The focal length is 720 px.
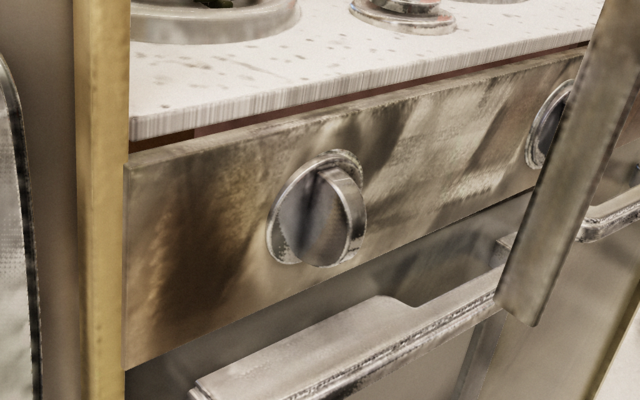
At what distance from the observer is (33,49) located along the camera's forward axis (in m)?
0.195

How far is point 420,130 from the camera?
0.321 meters

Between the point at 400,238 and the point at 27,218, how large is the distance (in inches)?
8.28

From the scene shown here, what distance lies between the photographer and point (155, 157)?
226mm

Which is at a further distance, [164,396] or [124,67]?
[164,396]

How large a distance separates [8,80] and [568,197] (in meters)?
0.165

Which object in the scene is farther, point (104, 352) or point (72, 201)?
point (104, 352)

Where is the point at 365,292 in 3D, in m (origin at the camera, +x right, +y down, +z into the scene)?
(0.023, 0.047, 0.368)

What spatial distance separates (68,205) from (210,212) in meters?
0.048

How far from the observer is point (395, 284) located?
0.385 metres

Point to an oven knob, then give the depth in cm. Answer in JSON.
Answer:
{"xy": [301, 226], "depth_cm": 28.8}

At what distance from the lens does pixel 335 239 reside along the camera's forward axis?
0.280m

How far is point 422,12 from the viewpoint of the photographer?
0.344 metres

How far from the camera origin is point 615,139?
21.5 centimetres

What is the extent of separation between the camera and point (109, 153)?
215mm

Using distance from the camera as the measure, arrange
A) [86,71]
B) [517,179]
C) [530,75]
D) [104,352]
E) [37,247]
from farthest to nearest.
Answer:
[517,179], [530,75], [104,352], [37,247], [86,71]

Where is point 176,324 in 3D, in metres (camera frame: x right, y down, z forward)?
(-0.053, 0.046, 0.267)

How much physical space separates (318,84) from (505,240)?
22.0 centimetres
